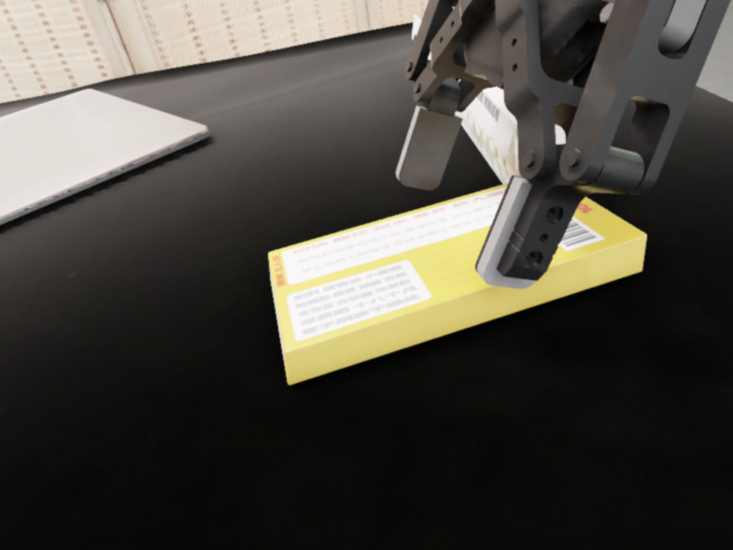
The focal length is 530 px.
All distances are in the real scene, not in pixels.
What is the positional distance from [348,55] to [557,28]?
0.518 meters

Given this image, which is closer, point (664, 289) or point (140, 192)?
point (664, 289)

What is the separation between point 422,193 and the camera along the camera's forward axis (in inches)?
12.04

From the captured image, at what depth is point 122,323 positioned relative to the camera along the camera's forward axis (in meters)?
0.250

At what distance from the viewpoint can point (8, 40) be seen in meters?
0.753

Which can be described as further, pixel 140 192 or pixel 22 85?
pixel 22 85

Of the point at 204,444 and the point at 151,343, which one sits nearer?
the point at 204,444

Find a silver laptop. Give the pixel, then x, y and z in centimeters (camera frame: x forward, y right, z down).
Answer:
(21, 182), at (40.7, -26.5, -7.1)

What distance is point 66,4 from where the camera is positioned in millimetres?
678

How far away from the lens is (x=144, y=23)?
0.700 meters

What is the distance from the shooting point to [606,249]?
0.668 feet

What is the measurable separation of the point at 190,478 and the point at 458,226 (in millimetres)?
147

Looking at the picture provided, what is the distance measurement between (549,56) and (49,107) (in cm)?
60.0

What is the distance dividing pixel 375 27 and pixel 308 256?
893mm

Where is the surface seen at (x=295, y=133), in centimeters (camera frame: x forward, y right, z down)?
(43.1, -5.8, -11.7)

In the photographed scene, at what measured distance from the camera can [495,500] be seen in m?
0.149

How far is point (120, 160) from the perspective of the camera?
1.350 feet

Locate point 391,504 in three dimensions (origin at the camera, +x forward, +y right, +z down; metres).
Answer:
(0.154, 0.007, 0.065)
